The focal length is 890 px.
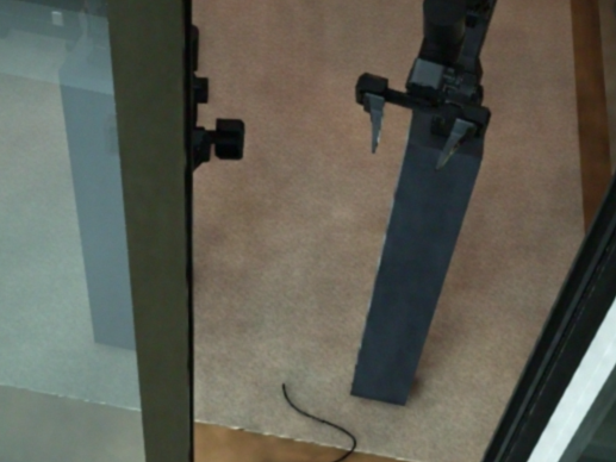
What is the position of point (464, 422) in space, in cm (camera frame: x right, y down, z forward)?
(38.7, 47.5, 220.5)

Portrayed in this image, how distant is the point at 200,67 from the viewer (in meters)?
3.076

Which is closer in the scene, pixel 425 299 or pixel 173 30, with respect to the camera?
pixel 173 30

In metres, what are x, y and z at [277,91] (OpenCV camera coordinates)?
(-0.104, -0.472, 3.028)

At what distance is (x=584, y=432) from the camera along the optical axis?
3.487ft

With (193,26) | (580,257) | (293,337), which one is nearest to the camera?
(580,257)

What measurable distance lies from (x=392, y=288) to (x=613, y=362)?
3.058ft

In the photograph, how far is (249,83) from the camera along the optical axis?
3040 millimetres

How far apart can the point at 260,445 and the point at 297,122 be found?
1183 mm

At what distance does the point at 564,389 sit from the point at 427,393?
1147mm

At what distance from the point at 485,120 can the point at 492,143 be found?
1.813m

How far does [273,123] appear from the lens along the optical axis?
114.67 inches

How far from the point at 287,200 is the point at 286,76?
0.601 meters

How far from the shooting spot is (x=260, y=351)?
2296mm

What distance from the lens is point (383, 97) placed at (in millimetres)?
1214

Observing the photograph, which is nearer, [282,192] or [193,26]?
[193,26]

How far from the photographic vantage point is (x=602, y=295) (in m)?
0.990

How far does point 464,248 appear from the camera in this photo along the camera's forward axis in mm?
2610

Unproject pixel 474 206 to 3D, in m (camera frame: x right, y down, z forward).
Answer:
(0.514, -0.075, 2.735)

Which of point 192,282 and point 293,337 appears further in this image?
point 293,337

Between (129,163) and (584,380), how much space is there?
0.598 metres

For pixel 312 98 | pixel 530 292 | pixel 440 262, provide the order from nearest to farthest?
pixel 440 262, pixel 530 292, pixel 312 98

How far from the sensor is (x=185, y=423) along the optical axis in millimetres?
1471
